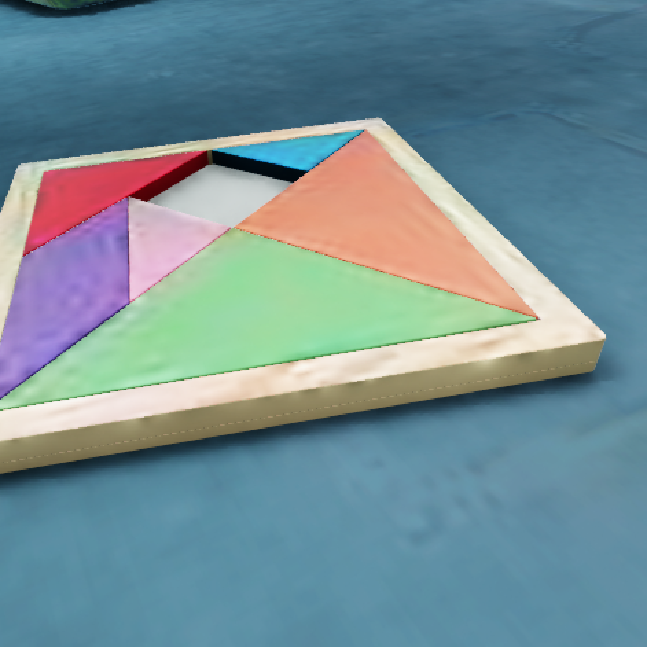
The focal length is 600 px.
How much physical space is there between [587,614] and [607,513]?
17 millimetres

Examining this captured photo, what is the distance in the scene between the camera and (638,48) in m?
0.289

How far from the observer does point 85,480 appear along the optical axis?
0.315ft

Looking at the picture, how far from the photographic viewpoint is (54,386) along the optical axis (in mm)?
100

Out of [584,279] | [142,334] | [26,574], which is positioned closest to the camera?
[26,574]

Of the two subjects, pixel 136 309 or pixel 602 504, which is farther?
pixel 136 309

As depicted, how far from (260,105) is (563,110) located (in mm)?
114

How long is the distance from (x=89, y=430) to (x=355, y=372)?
4.6 centimetres

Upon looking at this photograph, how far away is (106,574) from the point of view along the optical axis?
3.29 inches

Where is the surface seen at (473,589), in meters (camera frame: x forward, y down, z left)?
(0.085, 0.036, -0.020)

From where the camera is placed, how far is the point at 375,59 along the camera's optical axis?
289 millimetres

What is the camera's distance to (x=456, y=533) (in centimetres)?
9.1

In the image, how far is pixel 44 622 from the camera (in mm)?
78

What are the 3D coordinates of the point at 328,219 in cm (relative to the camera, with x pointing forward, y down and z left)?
(14.8, -2.6, -0.1)

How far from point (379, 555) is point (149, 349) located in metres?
0.053

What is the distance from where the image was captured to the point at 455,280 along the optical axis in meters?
0.127

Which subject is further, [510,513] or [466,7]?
[466,7]
